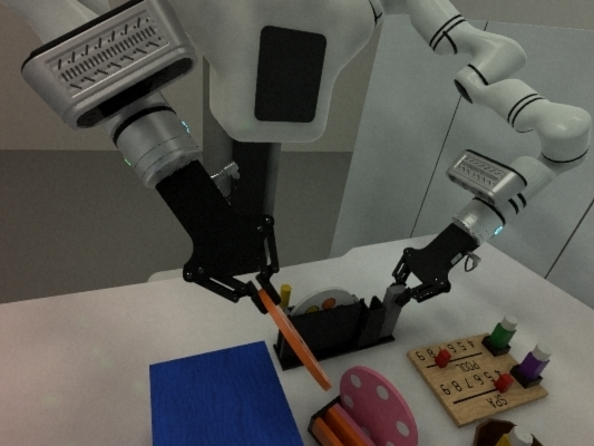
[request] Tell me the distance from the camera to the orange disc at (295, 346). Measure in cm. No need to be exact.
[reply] 26 centimeters
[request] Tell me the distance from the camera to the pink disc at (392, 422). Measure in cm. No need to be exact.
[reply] 36 centimeters
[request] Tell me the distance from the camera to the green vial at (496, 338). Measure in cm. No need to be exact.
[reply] 55 centimeters
